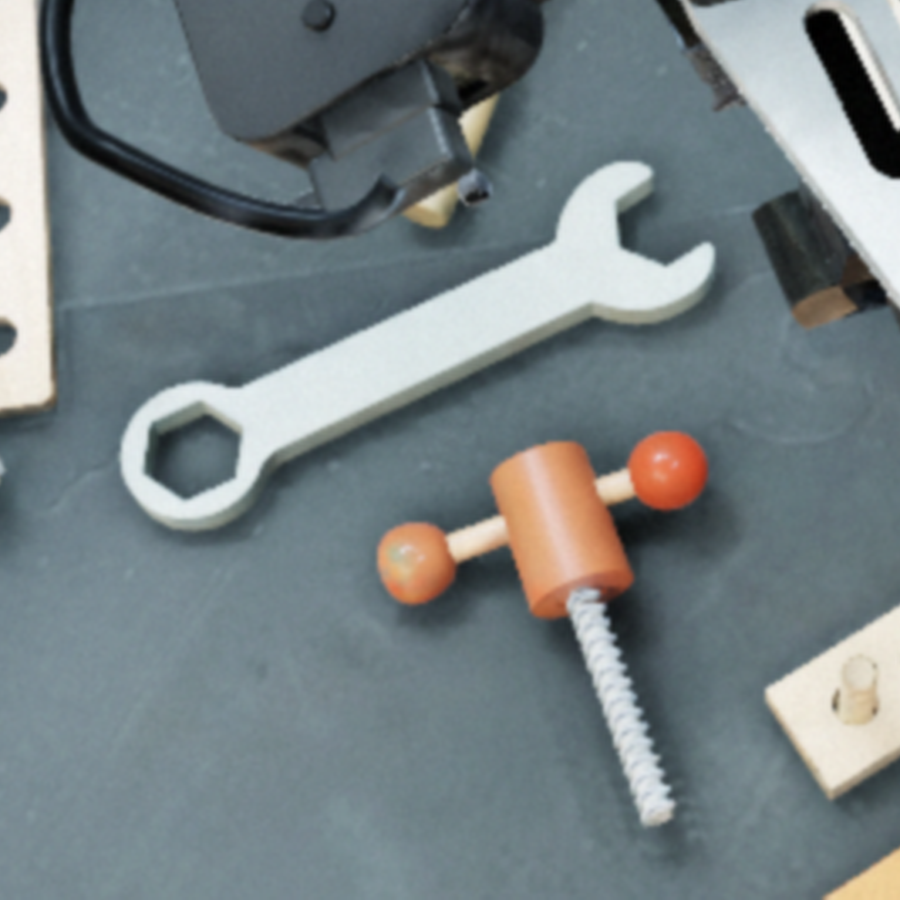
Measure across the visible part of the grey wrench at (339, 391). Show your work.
Actual span ≈ 14.1 cm
Endpoints: (133, 495), (625, 249)
Span in pixels = sqrt((625 - 133)^2 + (495 - 249)^2) = 550 px
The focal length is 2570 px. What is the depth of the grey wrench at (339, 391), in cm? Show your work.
Distance = focal length * actual span / span in pixels = 2570 * 14.1 / 550 = 65.9 cm
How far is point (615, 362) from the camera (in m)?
0.678
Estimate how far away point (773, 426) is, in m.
0.670
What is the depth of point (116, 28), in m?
0.725
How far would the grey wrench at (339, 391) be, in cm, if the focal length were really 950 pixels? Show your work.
Distance = focal length * actual span / span in pixels = 950 * 14.1 / 550 = 24.4 cm
